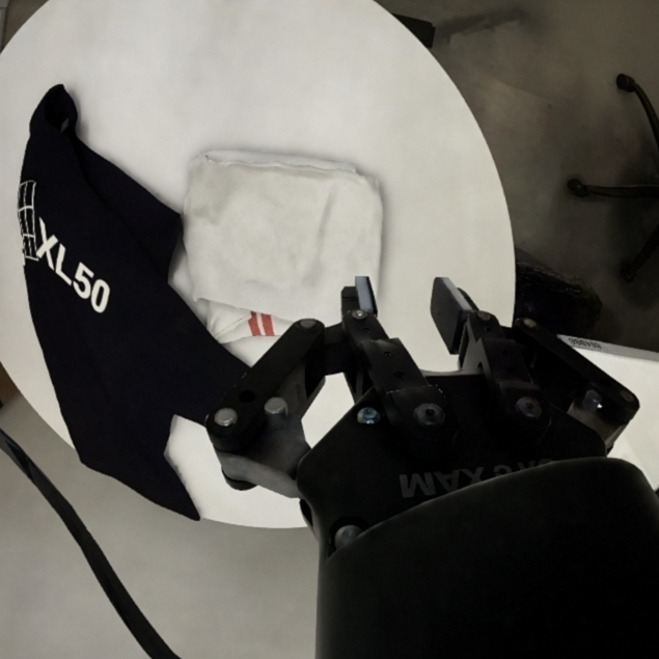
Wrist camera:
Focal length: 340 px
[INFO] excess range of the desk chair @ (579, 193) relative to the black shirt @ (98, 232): 46.9 cm
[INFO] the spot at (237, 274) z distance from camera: 30.5 cm
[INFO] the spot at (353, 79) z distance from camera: 21.2 cm
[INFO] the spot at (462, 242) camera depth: 26.7 cm
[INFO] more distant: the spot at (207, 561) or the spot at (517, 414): The spot at (207, 561)
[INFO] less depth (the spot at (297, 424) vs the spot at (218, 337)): The spot at (297, 424)
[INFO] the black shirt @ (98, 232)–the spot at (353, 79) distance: 29.1 cm
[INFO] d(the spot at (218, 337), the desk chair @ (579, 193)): 103.6 cm
